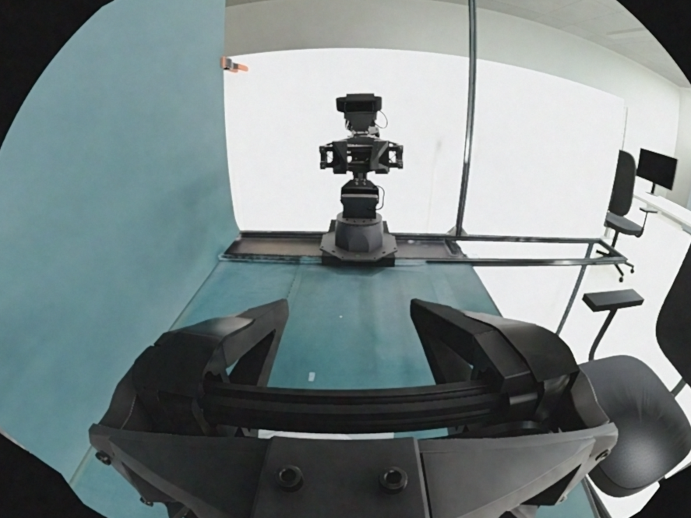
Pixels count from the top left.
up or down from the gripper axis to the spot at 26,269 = down
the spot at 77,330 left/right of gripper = left
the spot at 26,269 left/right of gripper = left
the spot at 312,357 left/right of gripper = left
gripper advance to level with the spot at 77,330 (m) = 0.099
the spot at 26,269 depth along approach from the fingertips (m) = 0.055
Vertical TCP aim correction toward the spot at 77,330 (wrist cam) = down
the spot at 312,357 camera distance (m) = 0.504
